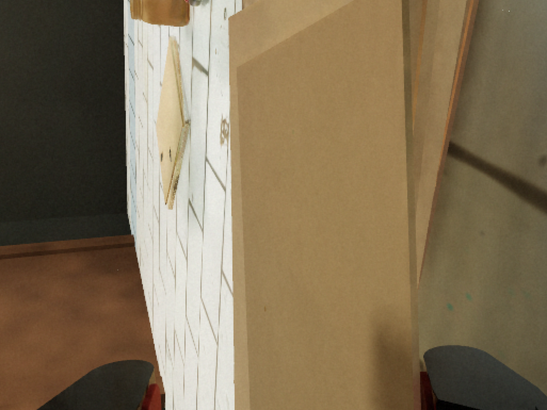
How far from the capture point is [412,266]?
7.41 inches

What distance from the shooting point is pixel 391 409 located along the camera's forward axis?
20.8cm

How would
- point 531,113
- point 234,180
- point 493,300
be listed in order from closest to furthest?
point 531,113 → point 493,300 → point 234,180

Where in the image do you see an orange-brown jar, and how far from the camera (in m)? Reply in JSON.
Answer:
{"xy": [173, 12], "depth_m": 0.891}

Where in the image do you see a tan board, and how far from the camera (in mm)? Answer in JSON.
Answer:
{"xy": [304, 400], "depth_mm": 297}

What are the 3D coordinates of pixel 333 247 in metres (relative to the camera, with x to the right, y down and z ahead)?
(0.027, 0.019, 0.247)

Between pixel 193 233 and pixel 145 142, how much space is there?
2.582 ft

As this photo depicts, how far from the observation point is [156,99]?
55.26 inches

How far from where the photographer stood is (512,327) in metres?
0.247

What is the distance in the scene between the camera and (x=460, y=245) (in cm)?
27.8

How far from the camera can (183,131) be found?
0.984 metres

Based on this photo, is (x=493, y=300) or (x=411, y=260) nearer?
(x=411, y=260)

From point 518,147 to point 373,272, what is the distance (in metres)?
0.089

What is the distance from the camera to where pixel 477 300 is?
0.269 metres

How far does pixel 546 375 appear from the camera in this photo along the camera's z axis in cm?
23.1

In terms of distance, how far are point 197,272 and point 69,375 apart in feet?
2.872

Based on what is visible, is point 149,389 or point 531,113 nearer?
point 149,389

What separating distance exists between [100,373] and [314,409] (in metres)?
0.119

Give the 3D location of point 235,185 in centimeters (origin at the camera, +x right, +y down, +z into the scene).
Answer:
(-2.9, -1.5, 41.7)
